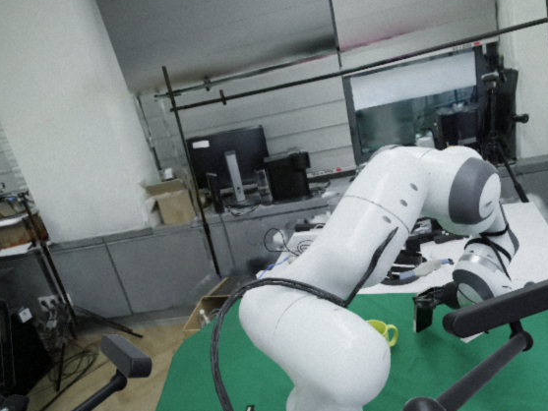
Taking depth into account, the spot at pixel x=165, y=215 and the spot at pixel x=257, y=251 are 2.1 feet apart.
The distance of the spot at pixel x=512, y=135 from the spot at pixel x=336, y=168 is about 3.5 feet.
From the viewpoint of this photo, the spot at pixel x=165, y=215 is 8.8 feet away.
